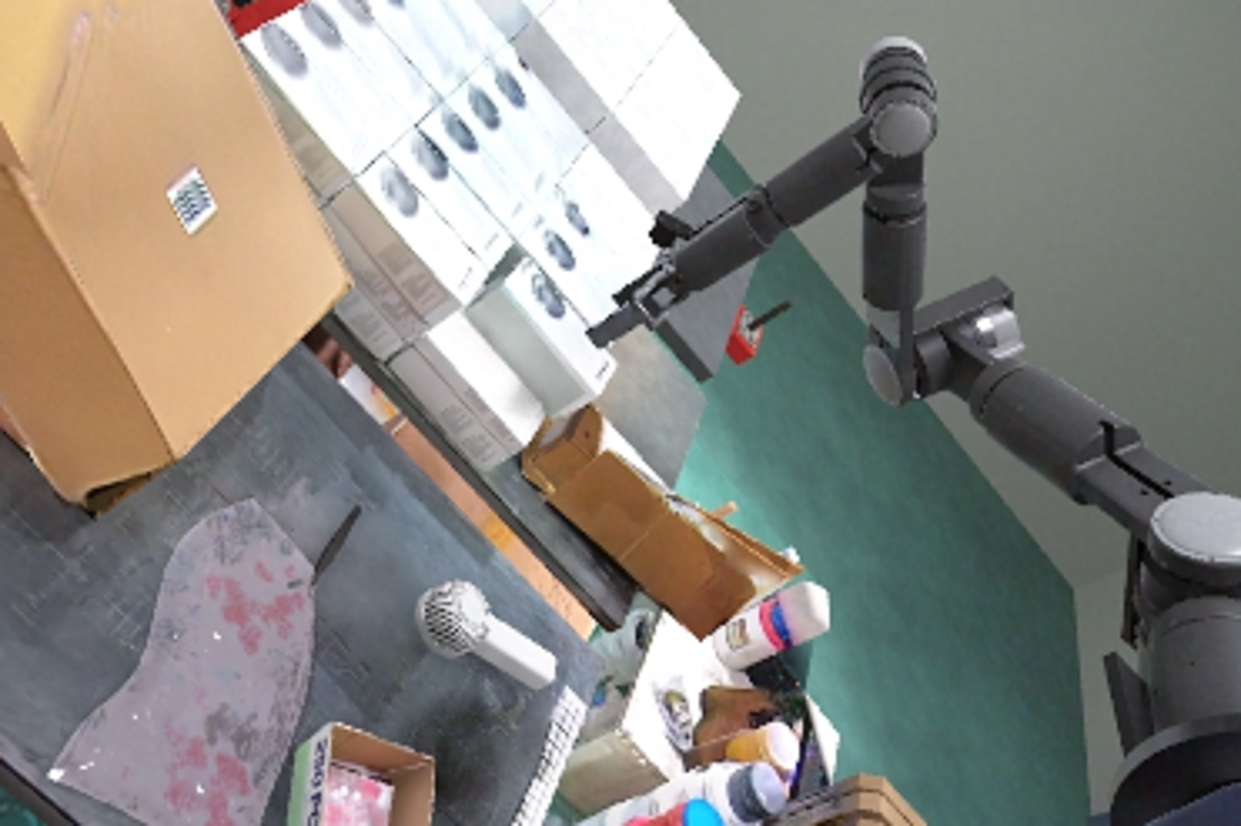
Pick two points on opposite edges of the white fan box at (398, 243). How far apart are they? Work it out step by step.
Real size ~ 14.1 cm
Opposite edges: (348, 186), (457, 309)
Apparent size = sqrt((457 - 348)**2 + (309 - 186)**2) = 164 px
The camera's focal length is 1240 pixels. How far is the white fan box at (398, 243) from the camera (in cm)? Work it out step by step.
Depth = focal length * real size / apparent size = 1240 * 14.1 / 164 = 106.6 cm
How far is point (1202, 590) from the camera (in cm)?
96.0
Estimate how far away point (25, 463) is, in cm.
83.6
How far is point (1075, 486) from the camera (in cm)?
105.9
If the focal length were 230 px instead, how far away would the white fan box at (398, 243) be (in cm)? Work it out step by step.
Depth = focal length * real size / apparent size = 230 * 14.1 / 164 = 19.8 cm
